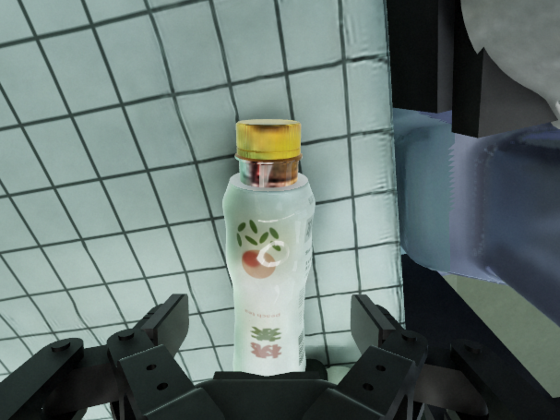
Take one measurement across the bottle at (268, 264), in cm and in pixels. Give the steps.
Real size: about 5.6 cm
Edge pixels: (227, 264), (310, 264)
Size in the image = 310 - 227 = 83 px
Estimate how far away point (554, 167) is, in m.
0.257
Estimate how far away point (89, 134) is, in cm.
19.1
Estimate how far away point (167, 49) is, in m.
0.170
